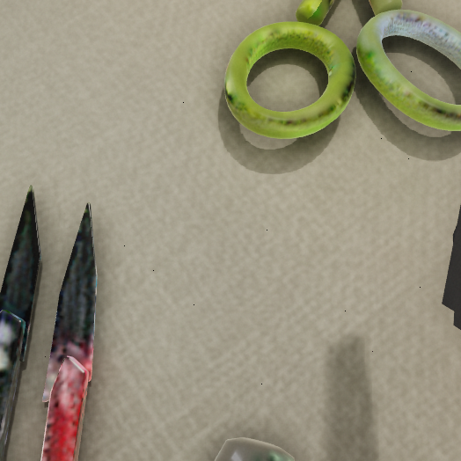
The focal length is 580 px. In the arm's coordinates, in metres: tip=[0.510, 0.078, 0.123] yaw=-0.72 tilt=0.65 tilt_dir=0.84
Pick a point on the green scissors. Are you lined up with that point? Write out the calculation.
Green scissors: pixel (401, 22)
Going straight down, the gripper lands at: (182, 285)
Error right in the image ≈ 0.053 m
Error up in the image ≈ 0.062 m
Image right, in the arm's axes = (cos(yaw), sin(yaw)) = (cos(-0.72), sin(-0.72)) = (0.752, -0.659)
Image up, in the arm's axes = (-sin(yaw), cos(yaw)) = (0.659, 0.752)
Move = error right * image right + error up * image up = 0.053 * (0.752, -0.659) + 0.062 * (0.659, 0.752) = (0.081, 0.012) m
New position = tip + move = (0.510, 0.078) + (0.081, 0.012) = (0.591, 0.090) m
Length of the move = sqrt(0.081^2 + 0.012^2) = 0.082 m
Lined up (within 0.02 m)? 0.082 >= 0.02, so no
